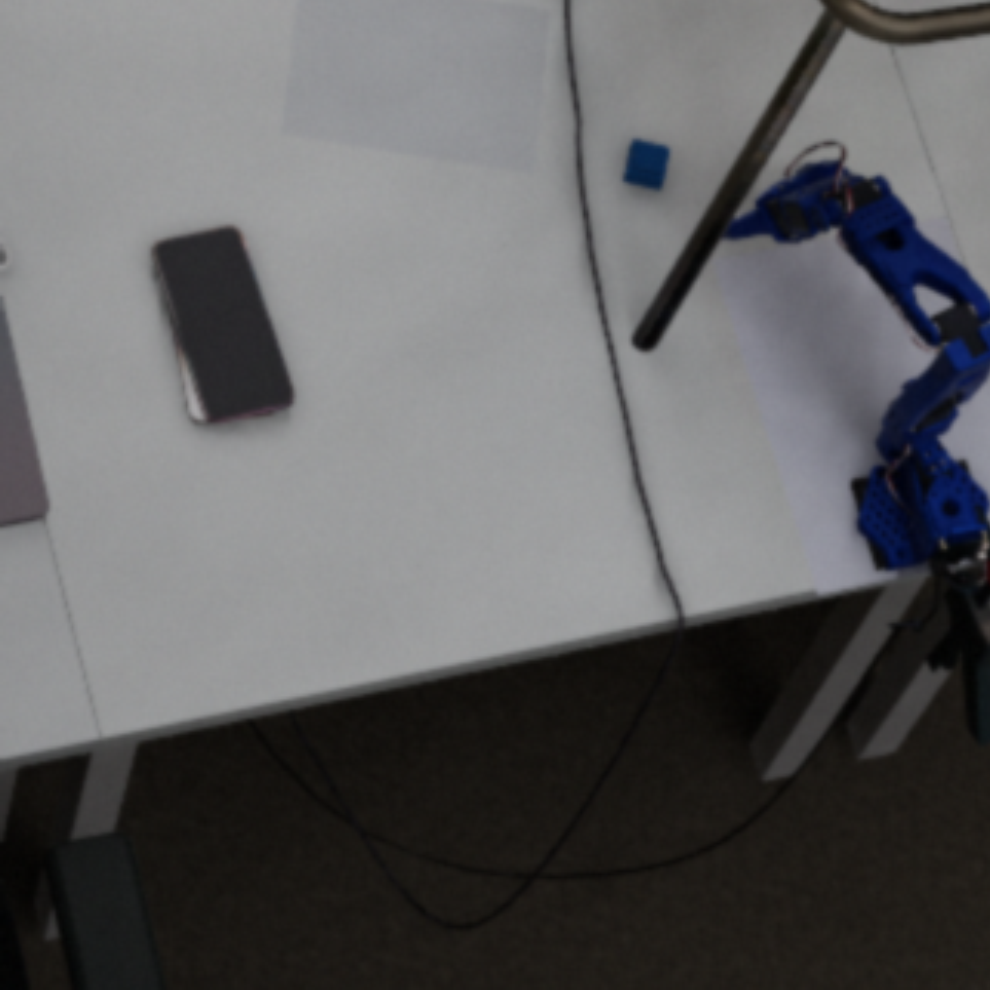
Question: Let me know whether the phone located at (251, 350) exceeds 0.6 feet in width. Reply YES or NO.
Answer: NO

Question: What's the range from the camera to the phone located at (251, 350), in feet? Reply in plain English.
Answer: Estimated at 12.0 feet.

